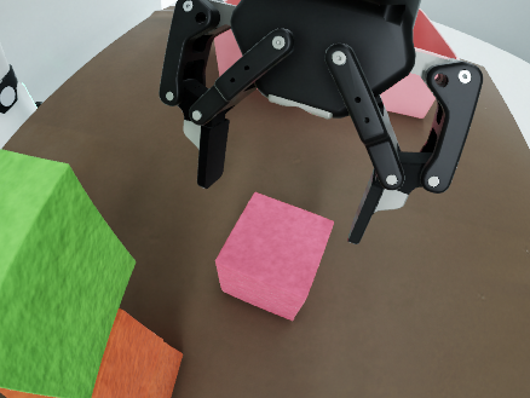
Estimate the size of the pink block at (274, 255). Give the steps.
True span ≈ 6.1 cm
Opposite edges: (228, 237), (315, 272)
Apparent span = sqrt((315 - 228)^2 + (272 - 237)^2) = 94 px
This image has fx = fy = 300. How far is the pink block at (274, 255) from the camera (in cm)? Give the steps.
Distance = focal length * true span / apparent span = 300 * 6.1 / 94 = 19.5 cm
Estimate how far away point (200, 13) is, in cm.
11.9
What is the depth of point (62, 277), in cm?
6.7
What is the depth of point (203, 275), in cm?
24.0
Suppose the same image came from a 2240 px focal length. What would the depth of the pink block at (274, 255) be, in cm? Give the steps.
Distance = focal length * true span / apparent span = 2240 * 6.1 / 94 = 145.4 cm
